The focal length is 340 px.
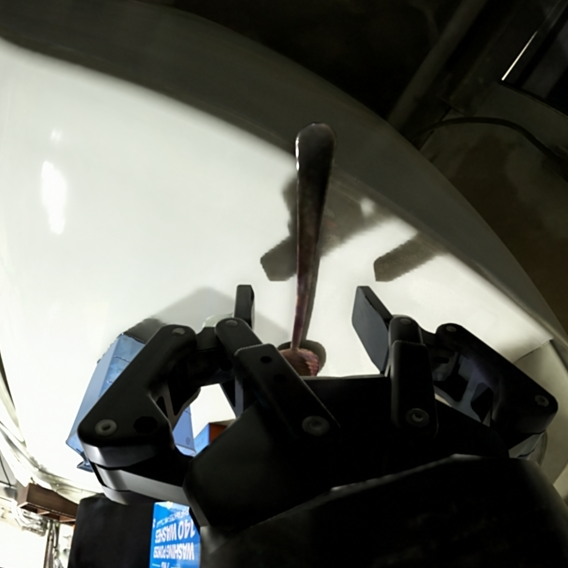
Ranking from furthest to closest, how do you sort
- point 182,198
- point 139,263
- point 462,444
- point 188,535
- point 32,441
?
point 32,441, point 188,535, point 139,263, point 182,198, point 462,444

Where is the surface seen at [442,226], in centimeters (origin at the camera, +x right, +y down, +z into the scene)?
(10.1, -3.7, 20.0)

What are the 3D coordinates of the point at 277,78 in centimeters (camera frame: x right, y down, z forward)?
(-0.4, -19.8, 29.0)

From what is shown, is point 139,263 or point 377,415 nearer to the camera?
point 377,415

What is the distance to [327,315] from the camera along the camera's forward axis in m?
0.201

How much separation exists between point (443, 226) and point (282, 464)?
0.185 metres

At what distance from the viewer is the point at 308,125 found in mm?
122

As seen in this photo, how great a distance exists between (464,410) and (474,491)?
3.59 inches

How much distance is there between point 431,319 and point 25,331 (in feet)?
0.928

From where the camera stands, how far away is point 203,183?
5.36 inches

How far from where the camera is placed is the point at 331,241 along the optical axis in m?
0.163

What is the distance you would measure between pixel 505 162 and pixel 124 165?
888 mm

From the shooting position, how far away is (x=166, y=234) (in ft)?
0.500

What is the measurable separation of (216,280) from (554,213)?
2.395 ft

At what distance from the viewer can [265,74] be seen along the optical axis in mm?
269

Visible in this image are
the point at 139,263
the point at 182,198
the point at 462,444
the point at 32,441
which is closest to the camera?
the point at 462,444

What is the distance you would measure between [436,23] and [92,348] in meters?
1.135

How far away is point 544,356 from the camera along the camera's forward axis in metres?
0.252

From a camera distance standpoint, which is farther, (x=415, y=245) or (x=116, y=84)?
(x=415, y=245)

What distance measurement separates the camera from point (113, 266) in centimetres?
16.2

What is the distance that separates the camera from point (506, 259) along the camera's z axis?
33.5 cm

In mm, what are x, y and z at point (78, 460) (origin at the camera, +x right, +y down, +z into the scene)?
(-301, 260, 393)

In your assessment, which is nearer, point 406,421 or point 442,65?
point 406,421
